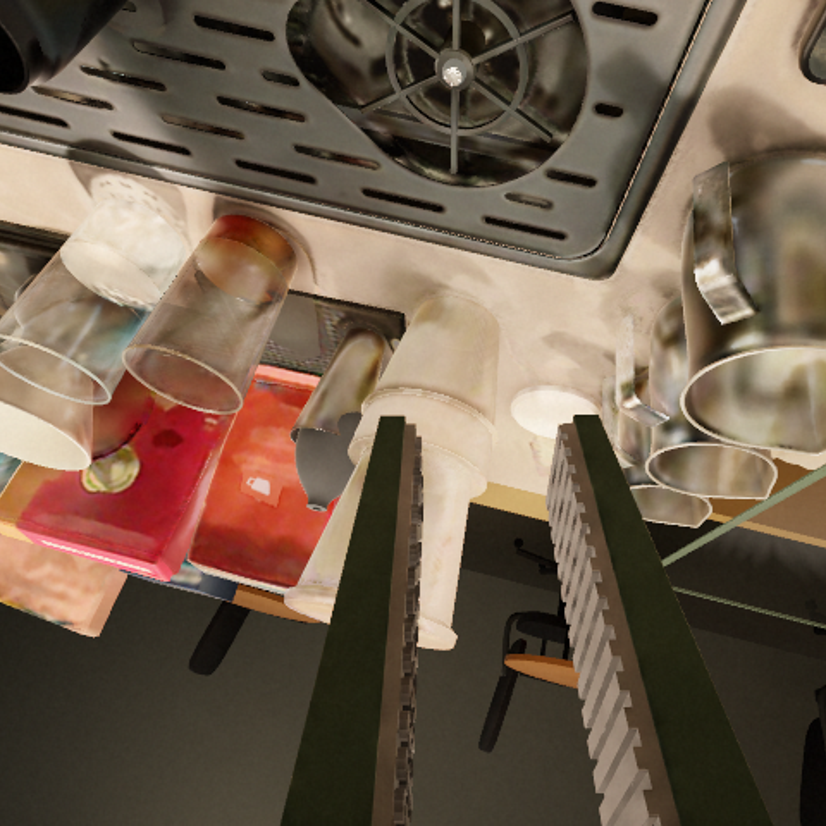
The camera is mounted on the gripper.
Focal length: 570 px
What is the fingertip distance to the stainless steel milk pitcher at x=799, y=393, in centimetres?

20.6

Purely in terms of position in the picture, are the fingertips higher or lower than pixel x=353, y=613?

higher

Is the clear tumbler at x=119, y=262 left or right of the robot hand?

left

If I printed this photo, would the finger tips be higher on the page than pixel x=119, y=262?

no

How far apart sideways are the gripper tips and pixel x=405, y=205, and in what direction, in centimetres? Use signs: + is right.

-3.0

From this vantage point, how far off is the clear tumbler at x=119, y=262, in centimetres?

33.5

